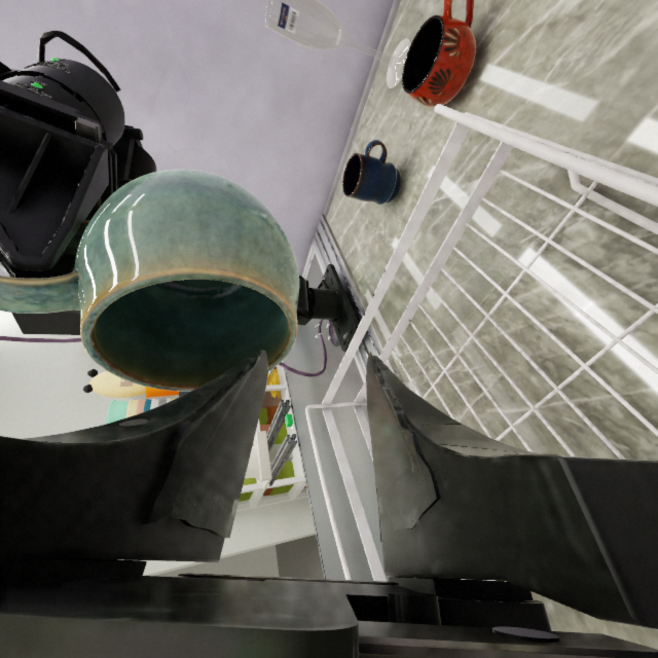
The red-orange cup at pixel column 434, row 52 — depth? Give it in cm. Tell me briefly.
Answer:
Looks like 40.2cm.
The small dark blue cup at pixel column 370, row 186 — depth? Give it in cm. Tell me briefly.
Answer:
Looks like 47.3cm.
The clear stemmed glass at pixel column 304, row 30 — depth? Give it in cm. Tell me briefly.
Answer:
Looks like 43.5cm.
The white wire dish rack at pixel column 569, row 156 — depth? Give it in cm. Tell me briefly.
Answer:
Looks like 14.1cm.
